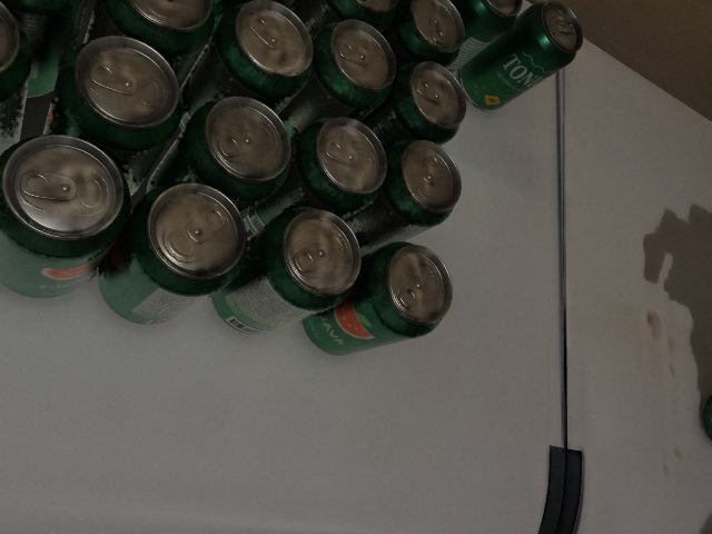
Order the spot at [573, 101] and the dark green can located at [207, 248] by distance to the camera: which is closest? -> the dark green can located at [207, 248]
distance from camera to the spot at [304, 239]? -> roughly 36.3 cm
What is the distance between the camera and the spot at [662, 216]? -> roughly 80.5 cm
